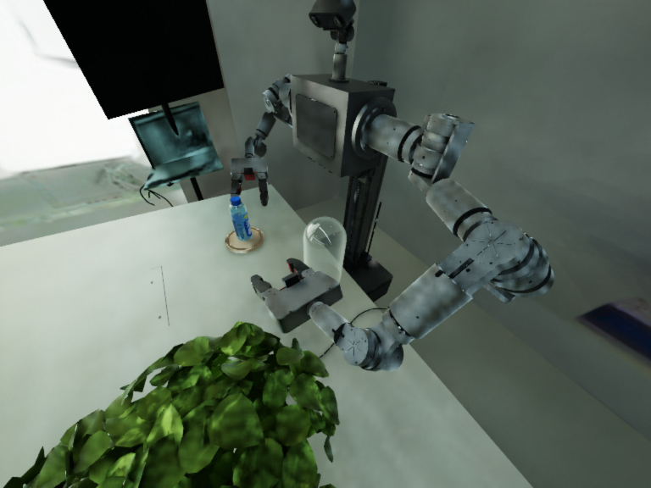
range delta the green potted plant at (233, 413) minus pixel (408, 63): -1201 millimetres
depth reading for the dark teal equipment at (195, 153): 1390 millimetres
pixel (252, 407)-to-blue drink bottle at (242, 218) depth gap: 606 millimetres
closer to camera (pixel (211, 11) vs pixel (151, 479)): Pixel (151, 479)
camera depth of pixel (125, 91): 920 millimetres
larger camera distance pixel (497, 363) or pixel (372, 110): Pixel (497, 363)
